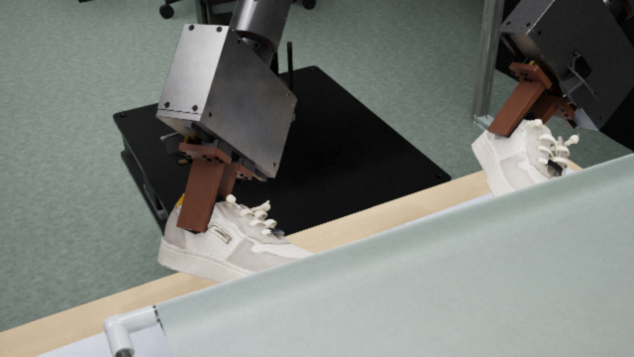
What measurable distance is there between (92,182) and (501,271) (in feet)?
5.296

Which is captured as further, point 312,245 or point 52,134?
point 52,134

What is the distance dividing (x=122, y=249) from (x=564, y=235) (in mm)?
1346

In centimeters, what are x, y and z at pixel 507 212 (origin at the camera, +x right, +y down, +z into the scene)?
(13.8, 2.5, 50.4)

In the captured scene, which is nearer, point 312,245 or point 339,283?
point 339,283

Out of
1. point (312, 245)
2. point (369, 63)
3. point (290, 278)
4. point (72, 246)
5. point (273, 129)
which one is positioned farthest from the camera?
point (369, 63)

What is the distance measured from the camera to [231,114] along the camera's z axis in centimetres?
57.3

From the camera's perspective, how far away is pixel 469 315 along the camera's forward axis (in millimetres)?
427

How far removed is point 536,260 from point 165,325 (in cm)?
24.5

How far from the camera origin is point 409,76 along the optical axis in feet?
7.856

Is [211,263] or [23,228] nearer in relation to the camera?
[211,263]

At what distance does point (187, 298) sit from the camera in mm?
431

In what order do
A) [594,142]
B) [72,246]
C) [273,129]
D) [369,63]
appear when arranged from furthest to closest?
[369,63] > [594,142] > [72,246] > [273,129]

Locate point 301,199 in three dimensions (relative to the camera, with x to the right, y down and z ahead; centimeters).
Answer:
(-2.6, 3.6, 116.4)

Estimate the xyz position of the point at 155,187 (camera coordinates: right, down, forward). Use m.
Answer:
(-0.279, 0.016, 1.199)

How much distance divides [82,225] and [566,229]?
1.467 metres

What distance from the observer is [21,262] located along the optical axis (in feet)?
5.355

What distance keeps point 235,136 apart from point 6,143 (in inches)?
67.70

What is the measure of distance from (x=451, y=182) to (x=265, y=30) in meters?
0.388

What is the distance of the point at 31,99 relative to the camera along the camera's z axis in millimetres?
2297

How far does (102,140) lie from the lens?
207.9cm

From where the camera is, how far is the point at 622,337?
411mm

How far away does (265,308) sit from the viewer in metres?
0.432
